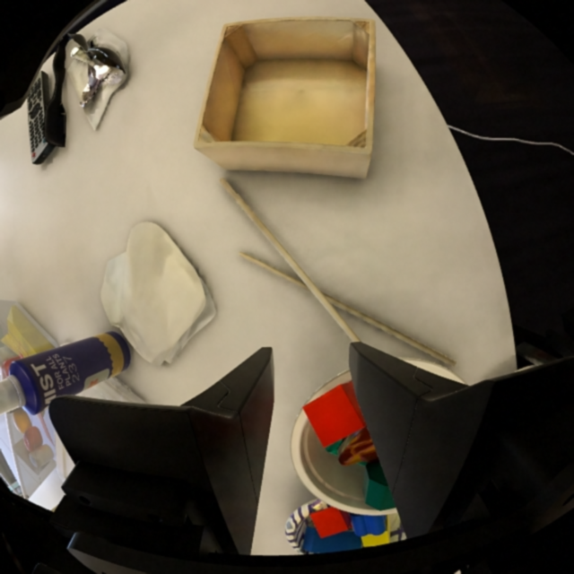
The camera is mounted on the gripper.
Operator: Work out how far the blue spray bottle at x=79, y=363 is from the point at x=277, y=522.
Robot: Approximately 0.295 meters.
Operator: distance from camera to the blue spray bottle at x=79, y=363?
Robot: Approximately 0.223 meters.
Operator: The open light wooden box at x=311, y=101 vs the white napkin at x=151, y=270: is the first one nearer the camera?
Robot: Yes.
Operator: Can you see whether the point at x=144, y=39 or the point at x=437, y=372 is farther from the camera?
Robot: The point at x=144, y=39.
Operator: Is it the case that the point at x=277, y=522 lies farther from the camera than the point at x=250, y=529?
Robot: Yes.
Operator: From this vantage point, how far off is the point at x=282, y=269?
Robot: Approximately 0.258 meters.
